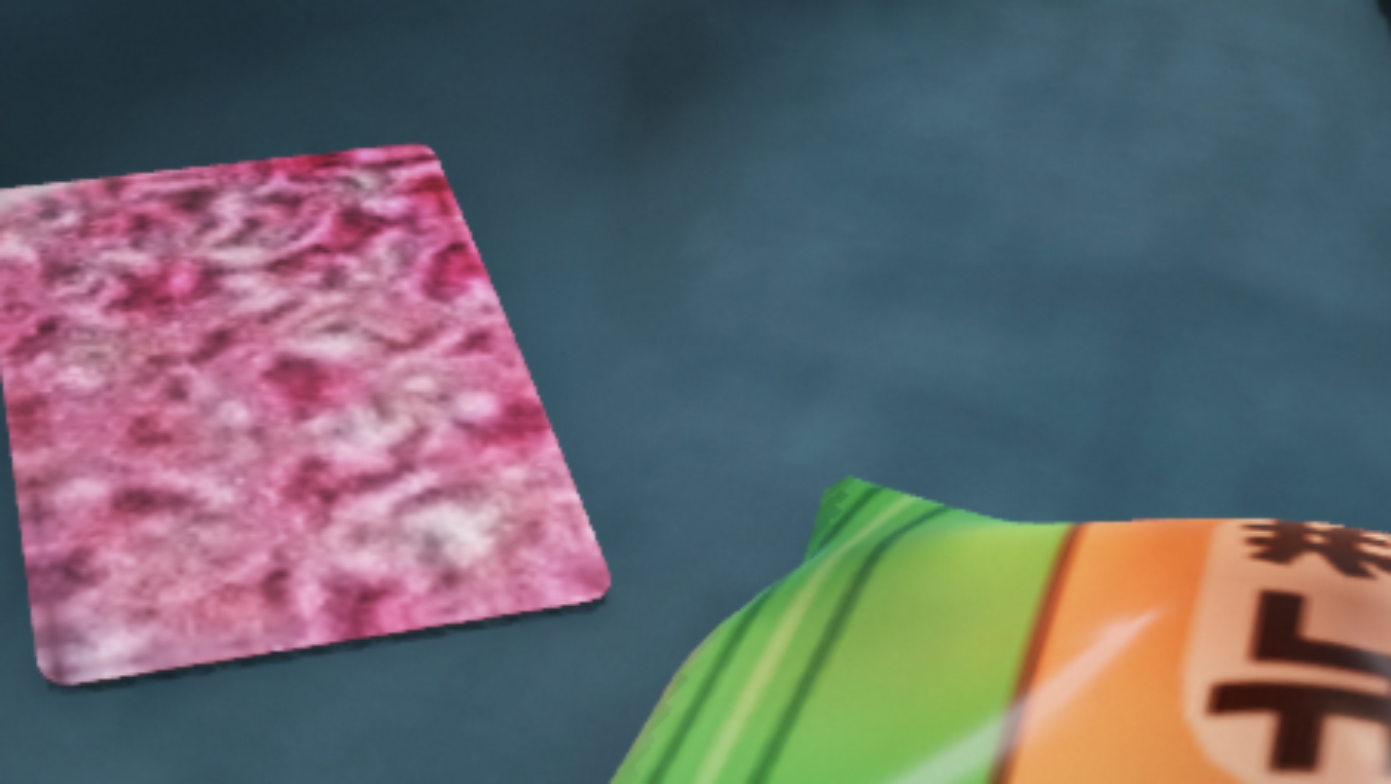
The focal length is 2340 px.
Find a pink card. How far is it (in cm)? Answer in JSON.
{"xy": [377, 467], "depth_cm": 24.2}
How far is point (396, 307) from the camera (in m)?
0.265
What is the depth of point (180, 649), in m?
0.220
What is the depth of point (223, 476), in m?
0.240
